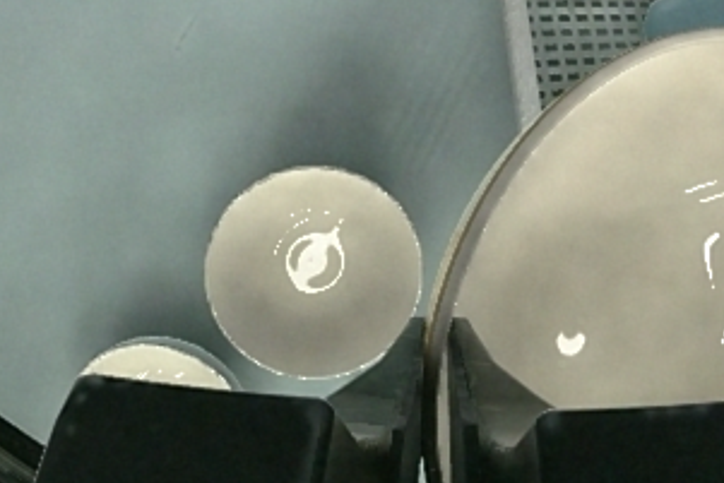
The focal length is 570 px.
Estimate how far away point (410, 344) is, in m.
0.118
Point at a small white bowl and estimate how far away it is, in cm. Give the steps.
Pixel: (289, 248)
Opposite edges: (205, 272), (422, 272)
Span in the image = 422 − 205 = 217 px
Real span ≈ 12.1 cm
Depth = focal length × real span ÷ span in the image = 570 × 12.1 ÷ 217 = 31.8 cm
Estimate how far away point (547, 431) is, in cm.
3.4
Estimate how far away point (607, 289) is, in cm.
20.2
